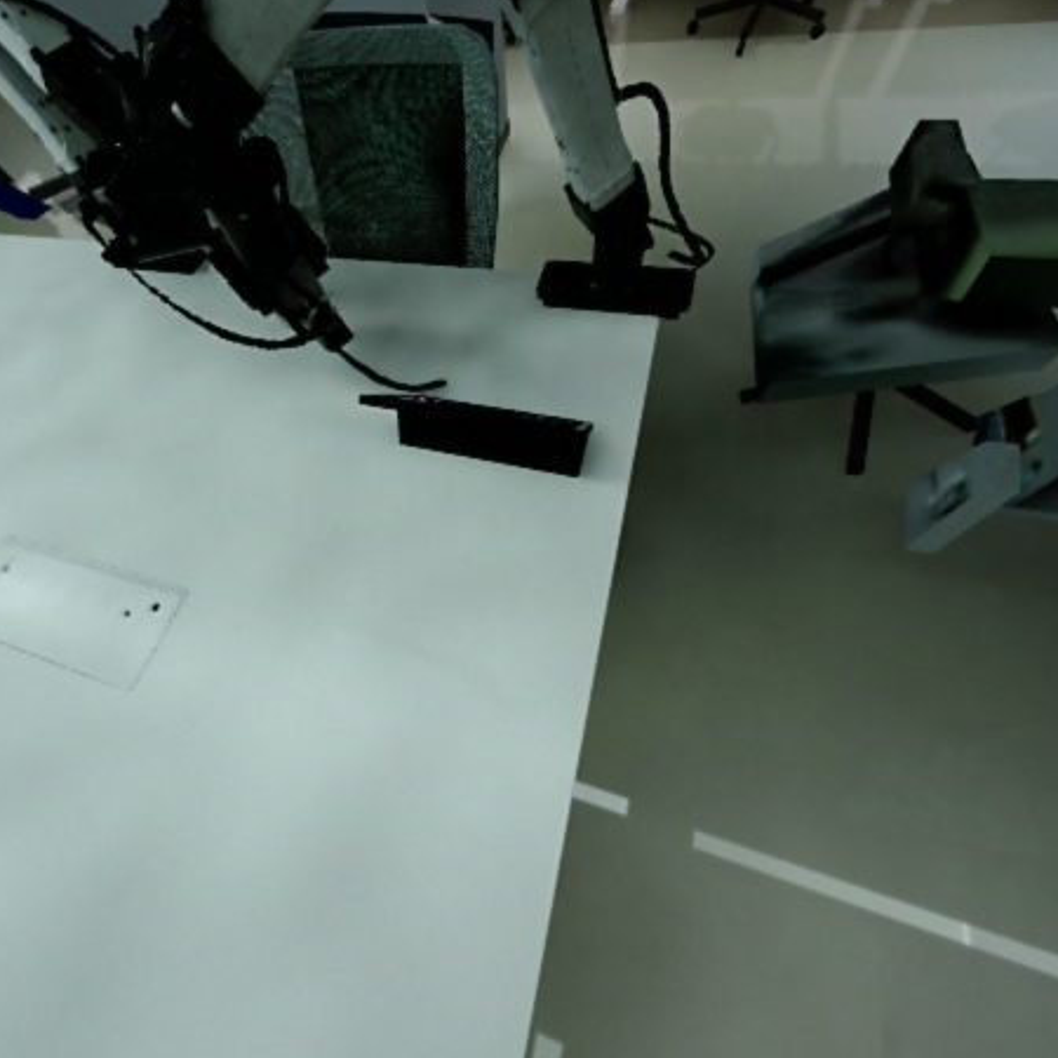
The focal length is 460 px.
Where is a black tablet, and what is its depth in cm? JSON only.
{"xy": [541, 438], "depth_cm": 50.5}
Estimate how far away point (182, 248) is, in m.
0.39
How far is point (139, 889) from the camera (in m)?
0.40
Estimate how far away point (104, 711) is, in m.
0.47
